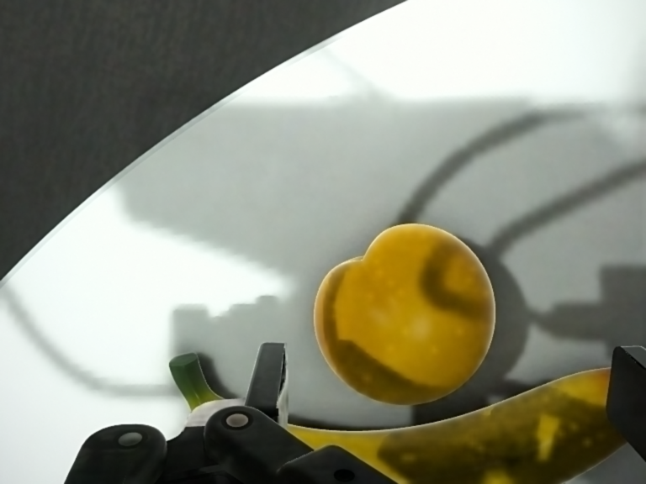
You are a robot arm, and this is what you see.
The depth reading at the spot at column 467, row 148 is 216 mm.
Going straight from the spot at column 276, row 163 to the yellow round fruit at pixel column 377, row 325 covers 75 mm.
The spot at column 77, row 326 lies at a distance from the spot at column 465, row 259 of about 152 mm.
